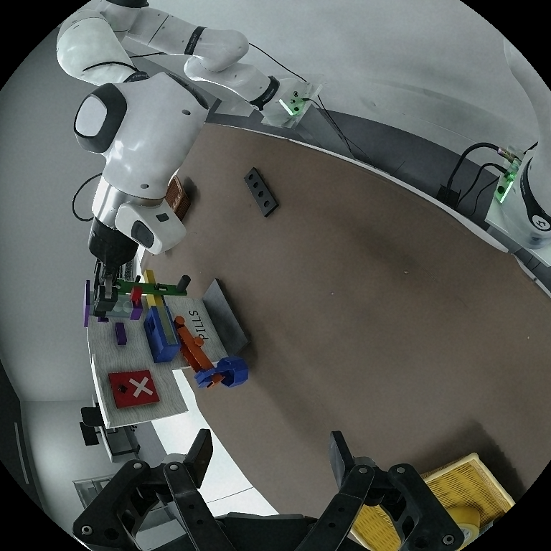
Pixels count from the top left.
Could you estimate how much farther the surface at (265, 355) is from the camera than the chute at (192, 349)? -> Subtracting the depth of the chute at (192, 349) from that of the surface at (265, 355) gives 2.6 inches.
how far away is the tag at (143, 394) from the chute at (192, 349) -> Measured in 3D, the distance from the chute at (192, 349) to the tag at (143, 394) is 5.4 inches.
What's the range from the camera to the tag at (143, 394)? -> The depth at the tag at (143, 394) is 12.4 inches.
Quick one: depth of the surface at (449, 136)? -> The camera sees the surface at (449, 136) at a depth of 28.4 inches.
